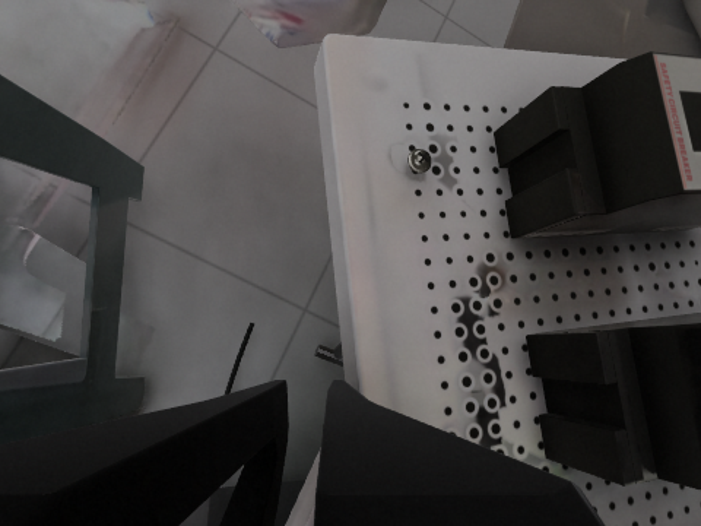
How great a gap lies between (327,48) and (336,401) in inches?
3.44

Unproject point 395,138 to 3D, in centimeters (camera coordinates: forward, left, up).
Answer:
(11.3, -1.2, 3.2)

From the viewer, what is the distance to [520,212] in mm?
112

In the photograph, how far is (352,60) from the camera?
114 mm

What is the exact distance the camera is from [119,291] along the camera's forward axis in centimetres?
50.1

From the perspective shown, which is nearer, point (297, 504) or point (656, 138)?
point (656, 138)

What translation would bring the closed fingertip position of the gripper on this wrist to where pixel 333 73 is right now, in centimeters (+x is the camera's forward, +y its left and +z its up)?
(0.8, -0.5, 8.1)

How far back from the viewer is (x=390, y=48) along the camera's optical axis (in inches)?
4.63

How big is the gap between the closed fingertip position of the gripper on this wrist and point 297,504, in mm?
36

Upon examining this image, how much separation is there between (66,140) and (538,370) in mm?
421

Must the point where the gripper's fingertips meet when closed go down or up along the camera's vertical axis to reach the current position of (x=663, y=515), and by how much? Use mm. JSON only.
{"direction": "down", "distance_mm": 32}

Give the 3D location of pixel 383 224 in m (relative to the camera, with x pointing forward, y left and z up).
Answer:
(0.108, -0.008, 0.009)

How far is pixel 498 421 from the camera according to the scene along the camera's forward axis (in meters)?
0.107

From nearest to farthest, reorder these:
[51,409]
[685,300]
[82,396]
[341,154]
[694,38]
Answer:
[341,154], [685,300], [694,38], [51,409], [82,396]

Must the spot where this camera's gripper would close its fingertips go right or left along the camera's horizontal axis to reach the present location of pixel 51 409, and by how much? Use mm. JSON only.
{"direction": "left", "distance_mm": 240}

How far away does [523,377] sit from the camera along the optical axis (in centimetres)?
11.1

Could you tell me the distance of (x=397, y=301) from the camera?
10.5cm

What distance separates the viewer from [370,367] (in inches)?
3.97

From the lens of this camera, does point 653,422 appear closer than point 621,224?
Yes

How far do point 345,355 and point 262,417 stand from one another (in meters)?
0.035

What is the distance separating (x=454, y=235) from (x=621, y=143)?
0.135 feet

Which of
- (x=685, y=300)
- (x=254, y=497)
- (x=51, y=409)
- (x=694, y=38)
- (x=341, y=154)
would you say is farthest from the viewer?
(x=51, y=409)

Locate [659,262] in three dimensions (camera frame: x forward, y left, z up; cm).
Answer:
(12.9, -9.2, 0.0)

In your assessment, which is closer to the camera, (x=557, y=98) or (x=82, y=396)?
(x=557, y=98)

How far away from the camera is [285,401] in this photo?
0.100 metres

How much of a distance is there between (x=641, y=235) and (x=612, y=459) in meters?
0.071

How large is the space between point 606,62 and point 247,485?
6.12 inches
